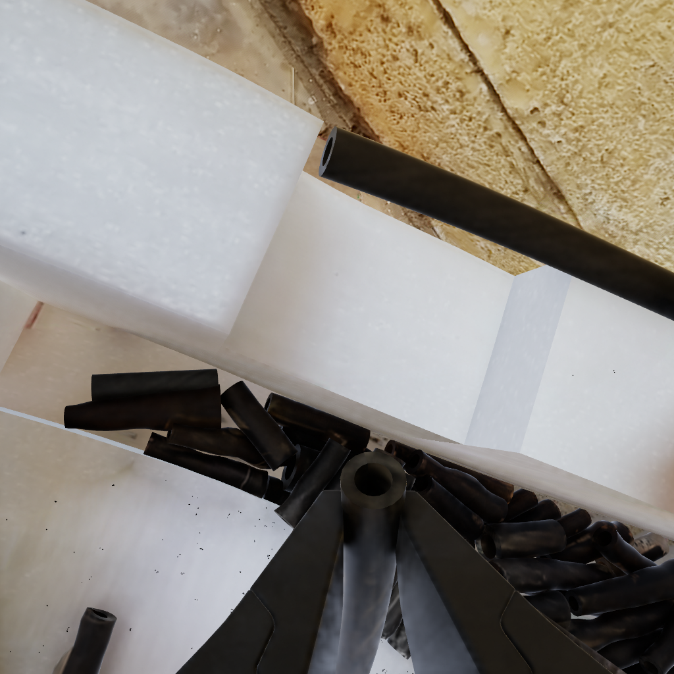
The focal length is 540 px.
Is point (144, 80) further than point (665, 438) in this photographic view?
No

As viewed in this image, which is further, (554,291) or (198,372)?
(198,372)

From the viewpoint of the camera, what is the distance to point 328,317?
6.07 inches

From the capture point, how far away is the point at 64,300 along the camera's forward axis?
177mm

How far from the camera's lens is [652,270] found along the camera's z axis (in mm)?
140

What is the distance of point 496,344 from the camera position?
0.167m

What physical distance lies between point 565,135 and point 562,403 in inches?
15.30

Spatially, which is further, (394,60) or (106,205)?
(394,60)

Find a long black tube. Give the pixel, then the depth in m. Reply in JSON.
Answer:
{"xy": [480, 211], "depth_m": 0.128}

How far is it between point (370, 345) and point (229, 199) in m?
0.059

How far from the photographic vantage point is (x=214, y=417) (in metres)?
0.225

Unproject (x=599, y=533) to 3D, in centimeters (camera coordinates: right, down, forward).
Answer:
(13.6, 10.1, 27.7)

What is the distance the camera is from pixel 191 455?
22.3cm

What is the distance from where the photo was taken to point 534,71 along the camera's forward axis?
44.1 cm

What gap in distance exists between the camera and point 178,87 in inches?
4.79

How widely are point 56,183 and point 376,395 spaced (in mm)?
96

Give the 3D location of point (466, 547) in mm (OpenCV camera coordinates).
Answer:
(20, 33, 84)

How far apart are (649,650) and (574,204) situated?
36.5 centimetres
